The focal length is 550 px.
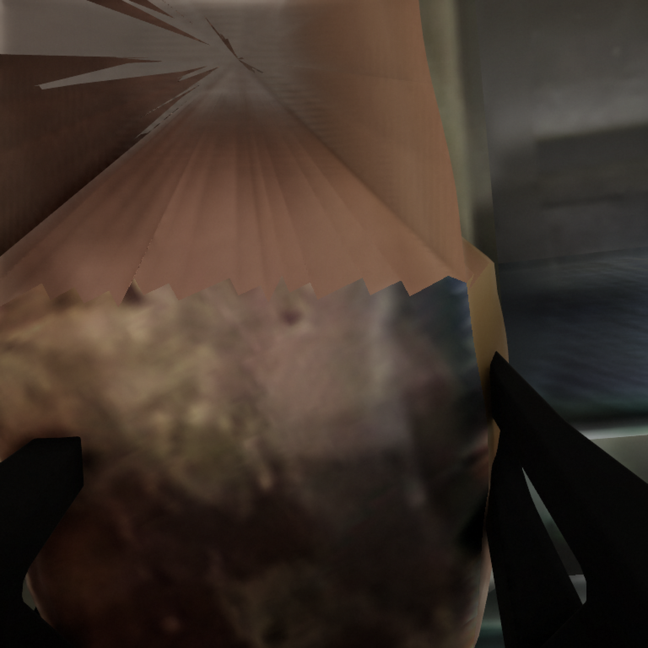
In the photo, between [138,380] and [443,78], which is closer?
[138,380]

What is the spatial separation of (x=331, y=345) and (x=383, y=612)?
0.057 metres

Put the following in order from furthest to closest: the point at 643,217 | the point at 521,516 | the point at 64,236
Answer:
the point at 643,217 → the point at 521,516 → the point at 64,236

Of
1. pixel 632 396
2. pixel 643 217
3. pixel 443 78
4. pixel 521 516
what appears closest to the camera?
pixel 521 516

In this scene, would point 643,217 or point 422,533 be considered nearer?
point 422,533

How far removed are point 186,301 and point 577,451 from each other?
0.071 m

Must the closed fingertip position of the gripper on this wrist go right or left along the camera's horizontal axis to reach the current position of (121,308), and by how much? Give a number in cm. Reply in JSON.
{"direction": "left", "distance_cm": 3.2}

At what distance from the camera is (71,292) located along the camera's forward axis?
93 mm

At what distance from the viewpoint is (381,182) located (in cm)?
10.4

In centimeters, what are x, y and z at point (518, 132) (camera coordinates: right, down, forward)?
(13.7, -13.4, 38.8)

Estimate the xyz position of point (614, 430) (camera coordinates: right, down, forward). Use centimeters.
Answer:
(9.0, 3.3, 17.2)

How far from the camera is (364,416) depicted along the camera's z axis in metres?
0.105

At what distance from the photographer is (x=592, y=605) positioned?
0.257ft

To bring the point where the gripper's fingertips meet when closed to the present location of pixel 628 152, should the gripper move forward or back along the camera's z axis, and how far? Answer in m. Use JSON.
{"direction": "forward", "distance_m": 0.251}

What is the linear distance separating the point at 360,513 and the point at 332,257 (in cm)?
5.0

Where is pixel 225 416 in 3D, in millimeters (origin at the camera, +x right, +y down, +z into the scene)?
(-18, 17, 103)

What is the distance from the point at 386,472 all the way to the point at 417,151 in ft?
0.200

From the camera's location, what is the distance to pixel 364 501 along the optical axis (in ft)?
0.355

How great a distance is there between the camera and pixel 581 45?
1.219 ft

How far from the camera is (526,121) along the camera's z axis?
0.386 metres

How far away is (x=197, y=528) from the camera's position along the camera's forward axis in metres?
0.106

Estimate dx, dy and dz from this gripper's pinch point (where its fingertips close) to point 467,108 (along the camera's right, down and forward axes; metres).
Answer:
(0.039, -0.064, 0.004)

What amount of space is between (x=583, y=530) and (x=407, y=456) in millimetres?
35

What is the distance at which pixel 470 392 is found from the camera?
11.0 centimetres

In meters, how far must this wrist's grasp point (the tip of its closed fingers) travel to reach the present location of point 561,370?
0.124

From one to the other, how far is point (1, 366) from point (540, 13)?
0.401 m

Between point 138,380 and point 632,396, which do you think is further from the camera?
point 632,396
